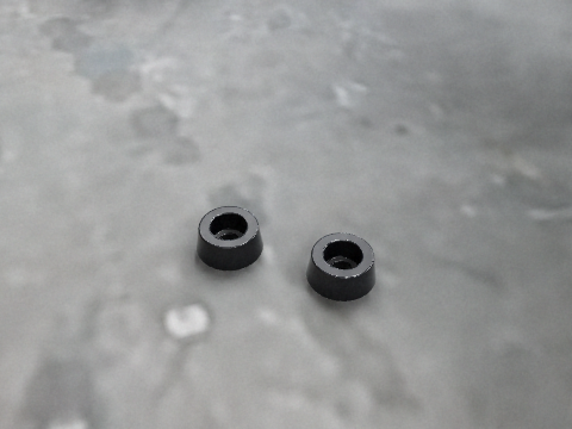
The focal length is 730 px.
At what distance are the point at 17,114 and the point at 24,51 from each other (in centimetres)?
3.5

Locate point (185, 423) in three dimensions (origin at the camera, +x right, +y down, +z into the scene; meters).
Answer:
(-0.019, 0.040, 0.139)

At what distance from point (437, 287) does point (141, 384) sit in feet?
0.223

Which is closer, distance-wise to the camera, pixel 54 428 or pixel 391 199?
pixel 54 428

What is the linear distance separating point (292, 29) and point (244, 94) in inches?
1.59

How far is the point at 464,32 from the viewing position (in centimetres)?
24.3

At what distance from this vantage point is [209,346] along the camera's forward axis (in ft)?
0.499

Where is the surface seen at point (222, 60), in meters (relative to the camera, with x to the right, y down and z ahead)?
(-0.020, -0.049, 0.230)

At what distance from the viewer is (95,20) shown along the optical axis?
247 millimetres

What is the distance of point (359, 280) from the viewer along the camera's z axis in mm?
157

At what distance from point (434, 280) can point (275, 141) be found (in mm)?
61

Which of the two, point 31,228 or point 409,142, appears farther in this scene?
point 409,142

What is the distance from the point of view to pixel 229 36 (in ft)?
0.789

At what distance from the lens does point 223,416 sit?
14.0 centimetres

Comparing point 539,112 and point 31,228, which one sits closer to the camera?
point 31,228

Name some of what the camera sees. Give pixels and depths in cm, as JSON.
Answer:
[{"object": "small black cylinder", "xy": [243, 241], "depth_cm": 16.3}]

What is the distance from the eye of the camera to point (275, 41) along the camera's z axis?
0.238m

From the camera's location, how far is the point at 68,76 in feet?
0.731
